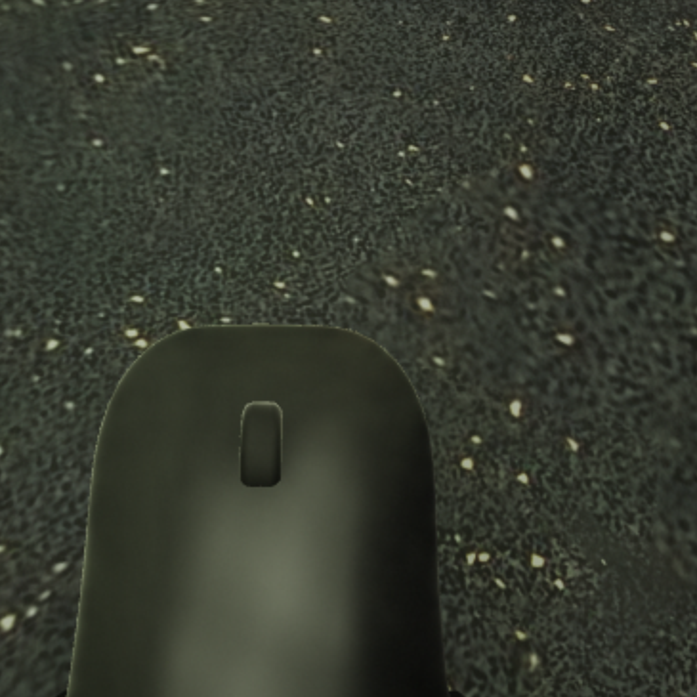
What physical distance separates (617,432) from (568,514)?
0.140ft

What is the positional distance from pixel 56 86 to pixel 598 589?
1.130 ft

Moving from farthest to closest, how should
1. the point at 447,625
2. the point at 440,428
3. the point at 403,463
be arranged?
the point at 440,428, the point at 447,625, the point at 403,463

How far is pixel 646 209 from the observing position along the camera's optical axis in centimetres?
33.4

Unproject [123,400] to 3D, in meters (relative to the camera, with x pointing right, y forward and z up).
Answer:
(-0.044, 0.126, -0.010)

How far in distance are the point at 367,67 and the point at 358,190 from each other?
79 millimetres

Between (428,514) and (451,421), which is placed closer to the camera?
(428,514)

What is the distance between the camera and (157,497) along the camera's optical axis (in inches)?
4.33

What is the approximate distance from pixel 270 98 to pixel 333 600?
0.951ft

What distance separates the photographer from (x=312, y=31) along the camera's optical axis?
0.351 metres

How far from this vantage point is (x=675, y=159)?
1.131 ft

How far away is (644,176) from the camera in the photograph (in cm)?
34.0

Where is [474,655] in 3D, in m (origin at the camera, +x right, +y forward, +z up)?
(0.045, 0.264, -0.112)

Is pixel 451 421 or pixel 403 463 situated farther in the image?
pixel 451 421

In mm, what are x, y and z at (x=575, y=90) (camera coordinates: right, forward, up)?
(122, 353, 140)

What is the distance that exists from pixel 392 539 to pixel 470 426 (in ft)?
0.603

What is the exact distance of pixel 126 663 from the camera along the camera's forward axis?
0.099 m

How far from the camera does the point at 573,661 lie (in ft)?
0.878

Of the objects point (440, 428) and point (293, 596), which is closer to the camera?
point (293, 596)

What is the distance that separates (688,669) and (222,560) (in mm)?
236

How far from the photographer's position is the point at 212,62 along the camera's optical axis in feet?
1.109

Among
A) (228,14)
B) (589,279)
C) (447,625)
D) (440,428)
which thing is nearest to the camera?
(447,625)

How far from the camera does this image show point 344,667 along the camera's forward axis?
10.0 centimetres
